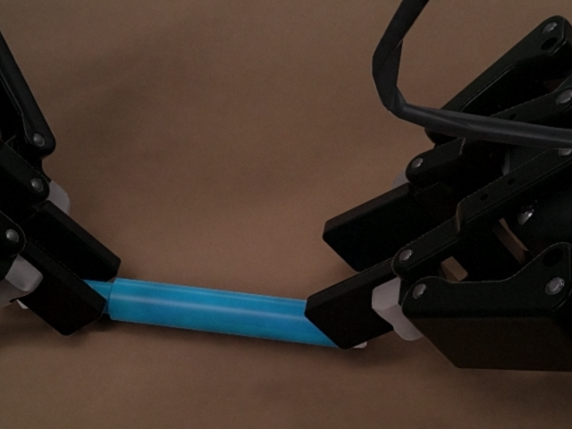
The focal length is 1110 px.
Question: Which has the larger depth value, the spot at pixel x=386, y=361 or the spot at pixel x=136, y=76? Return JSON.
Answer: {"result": "spot at pixel x=136, y=76"}

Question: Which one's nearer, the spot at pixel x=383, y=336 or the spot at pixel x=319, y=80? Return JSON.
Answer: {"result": "spot at pixel x=383, y=336"}

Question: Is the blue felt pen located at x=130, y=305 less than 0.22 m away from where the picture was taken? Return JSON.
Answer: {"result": false}

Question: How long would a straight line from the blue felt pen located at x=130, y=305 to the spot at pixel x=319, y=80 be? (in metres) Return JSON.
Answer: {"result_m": 0.166}

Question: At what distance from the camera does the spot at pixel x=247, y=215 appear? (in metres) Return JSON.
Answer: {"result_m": 0.444}

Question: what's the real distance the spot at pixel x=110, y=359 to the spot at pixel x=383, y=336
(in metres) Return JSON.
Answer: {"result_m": 0.097}

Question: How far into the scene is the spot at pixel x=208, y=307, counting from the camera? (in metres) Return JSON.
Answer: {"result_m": 0.390}

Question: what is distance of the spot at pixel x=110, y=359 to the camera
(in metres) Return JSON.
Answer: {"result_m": 0.390}

